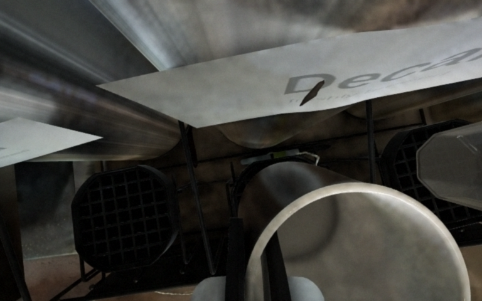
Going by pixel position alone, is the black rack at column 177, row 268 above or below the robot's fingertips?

The black rack at column 177, row 268 appears below the robot's fingertips in the shot.

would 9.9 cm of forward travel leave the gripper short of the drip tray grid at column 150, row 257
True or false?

false

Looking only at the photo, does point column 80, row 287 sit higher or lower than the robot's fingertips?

In the photo, point column 80, row 287 appears lower than the robot's fingertips.

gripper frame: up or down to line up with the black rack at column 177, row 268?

It's down in the gripper's frame.

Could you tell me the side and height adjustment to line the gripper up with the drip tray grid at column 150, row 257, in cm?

Translate 10.0 cm left and 10.5 cm down.

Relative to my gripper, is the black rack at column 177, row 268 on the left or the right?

The black rack at column 177, row 268? left.

